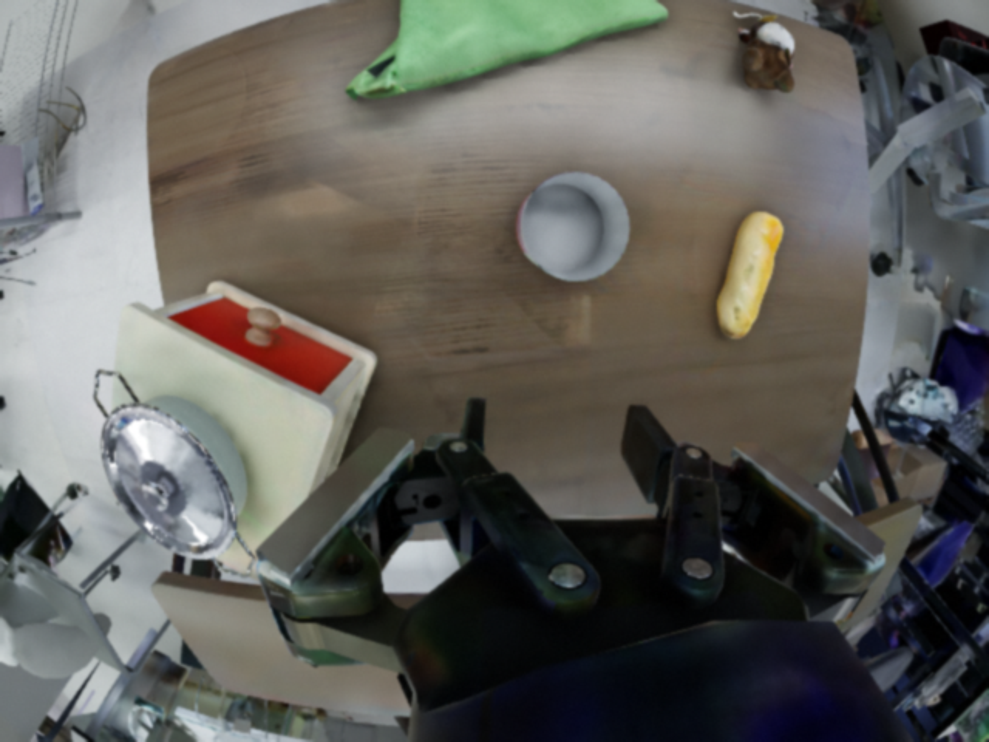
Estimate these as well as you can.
> If the gripper were to line up with the yellow bread roll at [736, 309], would it shift left or right?
right
> To line the tool tip up with the yellow bread roll at [736, 309], do you move up or down in the image?
up
> Forward gap along the tool axis between gripper tips and the yellow bread roll at [736, 309]?
about 12.8 cm
> up or down in the picture so the gripper points at the metal pot at [200, 421]
down
> Horizontal alignment with the metal pot at [200, 421] requires moving which way, left or right?
left
> What is the current distance between the fingertips and the spot at pixel [135, 343]?
about 23.3 cm
> what's the in-plane offset to the spot at pixel [195, 617] from the tool tip's line
24.8 cm left / 17.8 cm down
> how far till the fingertips are even with the metal pot at [200, 421]
about 2.0 cm
